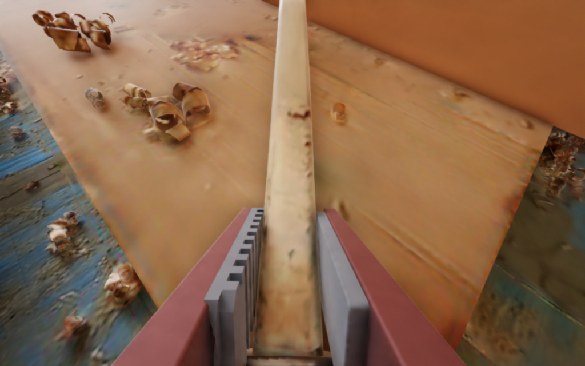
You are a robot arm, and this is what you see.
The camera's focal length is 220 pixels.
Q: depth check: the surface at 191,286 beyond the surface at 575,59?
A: no
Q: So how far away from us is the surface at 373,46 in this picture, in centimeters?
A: 17
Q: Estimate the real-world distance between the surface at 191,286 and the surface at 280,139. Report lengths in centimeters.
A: 6
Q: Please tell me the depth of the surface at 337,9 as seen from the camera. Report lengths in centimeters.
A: 17
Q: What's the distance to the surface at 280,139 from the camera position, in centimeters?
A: 8
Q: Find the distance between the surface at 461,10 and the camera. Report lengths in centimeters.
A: 13
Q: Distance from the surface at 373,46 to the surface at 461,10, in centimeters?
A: 6
